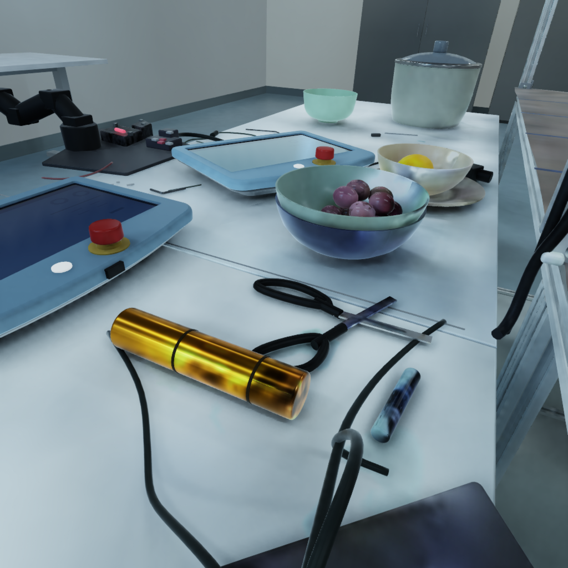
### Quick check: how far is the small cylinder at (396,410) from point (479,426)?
2.4 in

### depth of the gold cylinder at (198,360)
11.2 in

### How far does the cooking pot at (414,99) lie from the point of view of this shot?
42.5 in

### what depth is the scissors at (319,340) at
13.2 in

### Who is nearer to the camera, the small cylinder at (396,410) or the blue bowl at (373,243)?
the small cylinder

